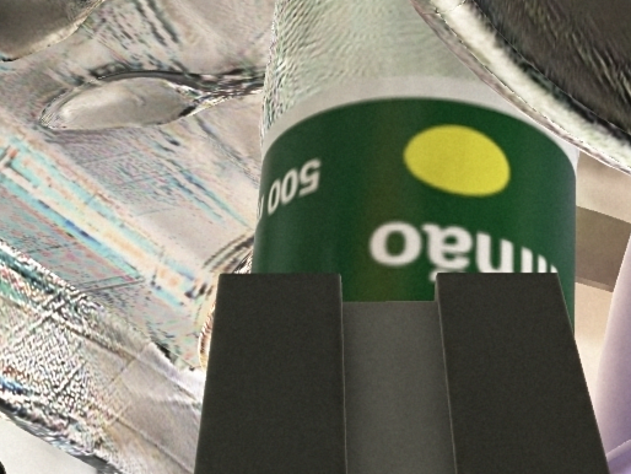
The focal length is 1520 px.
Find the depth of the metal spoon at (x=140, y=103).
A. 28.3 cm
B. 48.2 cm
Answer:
B.
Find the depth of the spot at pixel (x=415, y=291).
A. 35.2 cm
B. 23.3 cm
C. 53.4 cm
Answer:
B.
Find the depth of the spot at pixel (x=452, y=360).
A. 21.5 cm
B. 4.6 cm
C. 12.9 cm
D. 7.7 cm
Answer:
D.
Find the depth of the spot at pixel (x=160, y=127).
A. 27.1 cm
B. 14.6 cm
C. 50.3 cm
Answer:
C.
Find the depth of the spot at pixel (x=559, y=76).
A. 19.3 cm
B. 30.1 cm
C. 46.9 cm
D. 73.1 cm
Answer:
A.
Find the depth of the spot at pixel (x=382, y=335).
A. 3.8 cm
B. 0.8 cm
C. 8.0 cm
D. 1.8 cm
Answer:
C.
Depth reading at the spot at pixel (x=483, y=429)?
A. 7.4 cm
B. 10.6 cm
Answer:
A.
